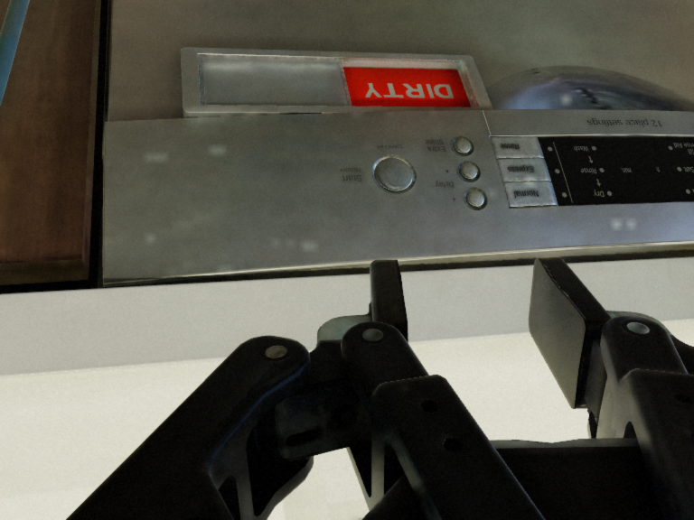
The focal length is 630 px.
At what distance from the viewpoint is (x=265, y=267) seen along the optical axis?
30.1 centimetres

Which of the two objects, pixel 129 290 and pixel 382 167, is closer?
pixel 129 290

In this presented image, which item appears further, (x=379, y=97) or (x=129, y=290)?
(x=379, y=97)

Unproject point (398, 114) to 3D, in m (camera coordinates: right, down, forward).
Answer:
(0.028, -0.080, 0.350)

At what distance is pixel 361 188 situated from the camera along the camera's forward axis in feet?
1.064

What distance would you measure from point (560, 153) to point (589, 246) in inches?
2.30

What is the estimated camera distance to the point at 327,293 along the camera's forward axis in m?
0.298

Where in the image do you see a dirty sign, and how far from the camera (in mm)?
(272, 82), 354 mm

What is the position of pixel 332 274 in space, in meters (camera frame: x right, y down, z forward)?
(-0.007, 0.007, 0.314)

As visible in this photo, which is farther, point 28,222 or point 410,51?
point 410,51

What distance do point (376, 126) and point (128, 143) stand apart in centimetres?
12.8

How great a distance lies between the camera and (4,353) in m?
0.256

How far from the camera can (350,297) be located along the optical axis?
0.980 feet

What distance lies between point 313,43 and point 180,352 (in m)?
0.221

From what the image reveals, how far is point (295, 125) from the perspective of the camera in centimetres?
33.6

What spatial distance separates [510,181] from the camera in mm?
343

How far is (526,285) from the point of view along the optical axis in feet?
1.051

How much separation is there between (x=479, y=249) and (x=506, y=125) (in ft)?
0.270
